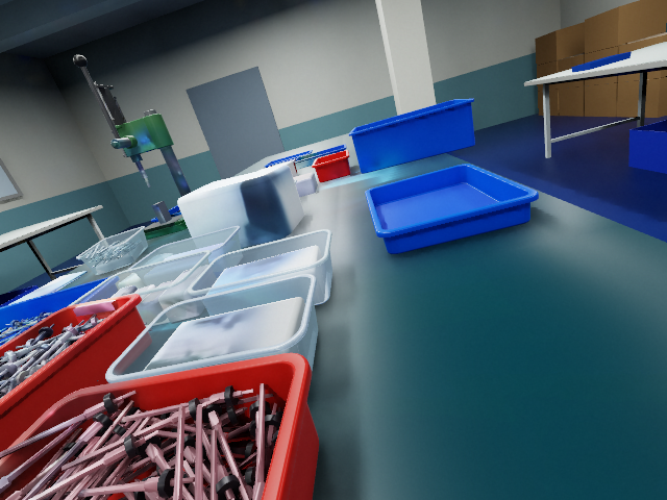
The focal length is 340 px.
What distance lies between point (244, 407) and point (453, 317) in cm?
20.9

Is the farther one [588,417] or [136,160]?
[136,160]

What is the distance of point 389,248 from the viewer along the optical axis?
0.497m

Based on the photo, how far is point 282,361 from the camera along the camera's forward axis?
23.1 centimetres

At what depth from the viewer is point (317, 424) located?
0.259 meters

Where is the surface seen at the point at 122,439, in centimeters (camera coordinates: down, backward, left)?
(12.7, -22.6, 14.2)

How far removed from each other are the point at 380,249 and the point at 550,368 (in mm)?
308

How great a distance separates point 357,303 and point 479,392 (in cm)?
18.0

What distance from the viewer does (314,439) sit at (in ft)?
0.753

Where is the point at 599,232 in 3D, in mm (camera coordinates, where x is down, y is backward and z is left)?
(-20, -400, -317)

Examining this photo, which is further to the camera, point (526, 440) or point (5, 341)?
point (5, 341)

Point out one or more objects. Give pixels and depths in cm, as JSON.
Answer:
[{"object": "deep blue bin", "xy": [380, 140], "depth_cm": 110.5}, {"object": "blue tray", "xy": [459, 196], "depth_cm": 65.7}]

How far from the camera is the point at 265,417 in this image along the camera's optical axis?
212 millimetres

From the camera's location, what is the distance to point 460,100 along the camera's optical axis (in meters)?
1.170

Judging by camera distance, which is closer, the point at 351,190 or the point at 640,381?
the point at 640,381

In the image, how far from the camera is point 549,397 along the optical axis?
22.8 centimetres

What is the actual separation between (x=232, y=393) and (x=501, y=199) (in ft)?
1.677

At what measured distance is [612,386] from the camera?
0.729 ft
